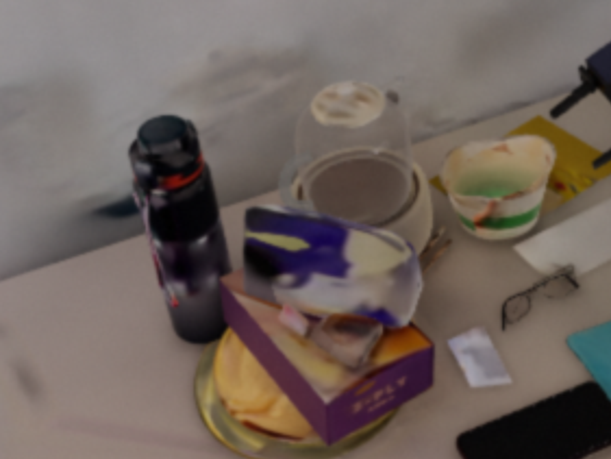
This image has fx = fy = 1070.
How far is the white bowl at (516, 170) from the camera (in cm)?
140.6
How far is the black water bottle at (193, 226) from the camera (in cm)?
112.7
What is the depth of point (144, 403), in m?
1.177
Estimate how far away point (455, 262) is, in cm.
132.4
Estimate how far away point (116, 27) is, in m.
1.253
